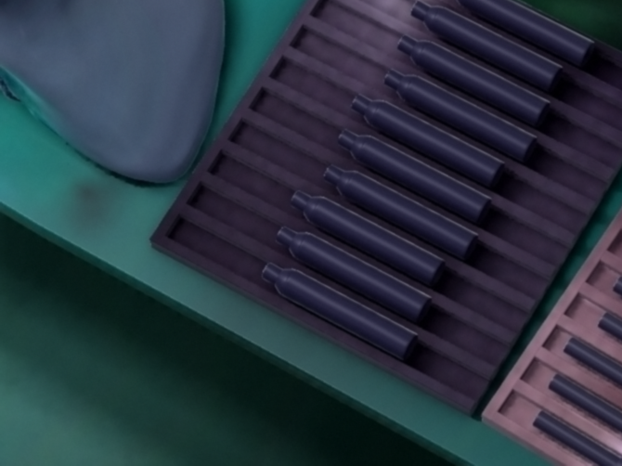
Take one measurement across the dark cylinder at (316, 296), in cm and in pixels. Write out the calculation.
Physical size ~ 15.4 cm
Edge pixels: (264, 269), (413, 348)
Size in pixels = sqrt((413 - 264)**2 + (348 - 269)**2) = 169 px
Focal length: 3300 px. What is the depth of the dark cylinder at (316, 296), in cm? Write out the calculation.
Distance from the camera = focal length * physical size / size in pixels = 3300 * 15.4 / 169 = 300.7 cm
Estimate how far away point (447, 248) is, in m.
2.94
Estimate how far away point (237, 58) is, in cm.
306.3
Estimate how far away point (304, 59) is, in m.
3.04
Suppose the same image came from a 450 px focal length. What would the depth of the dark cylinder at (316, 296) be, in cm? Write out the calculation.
Distance from the camera = focal length * physical size / size in pixels = 450 * 15.4 / 169 = 41.0 cm
